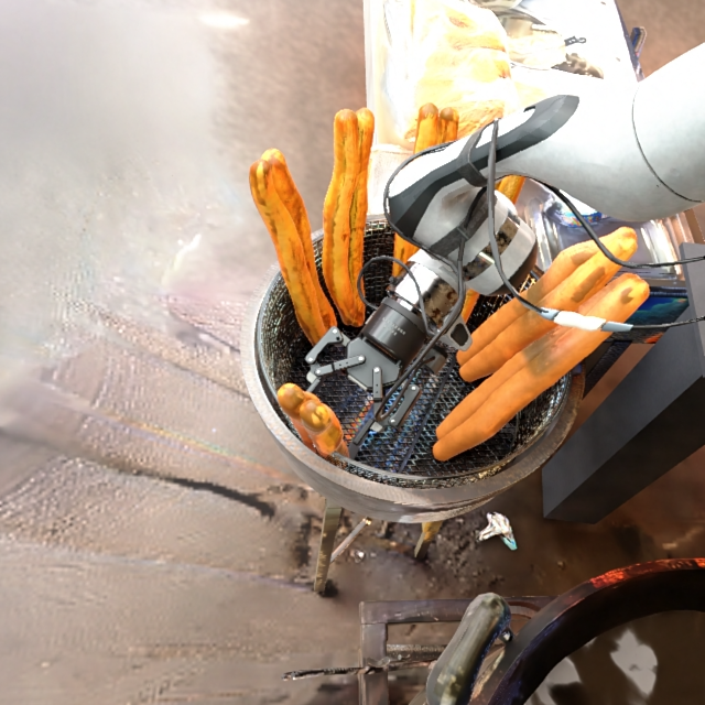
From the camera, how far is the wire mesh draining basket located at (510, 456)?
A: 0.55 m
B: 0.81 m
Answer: B: 0.81 m
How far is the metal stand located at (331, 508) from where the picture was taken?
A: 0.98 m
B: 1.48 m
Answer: A: 0.98 m
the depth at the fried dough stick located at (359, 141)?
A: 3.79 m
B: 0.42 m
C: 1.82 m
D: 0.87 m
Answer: D: 0.87 m
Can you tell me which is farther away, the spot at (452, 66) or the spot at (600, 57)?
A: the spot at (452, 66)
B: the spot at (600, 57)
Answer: B: the spot at (600, 57)
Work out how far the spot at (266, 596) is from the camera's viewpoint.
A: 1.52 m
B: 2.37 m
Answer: A: 1.52 m
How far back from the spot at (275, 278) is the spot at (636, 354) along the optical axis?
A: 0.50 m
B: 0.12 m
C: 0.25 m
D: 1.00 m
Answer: D: 1.00 m
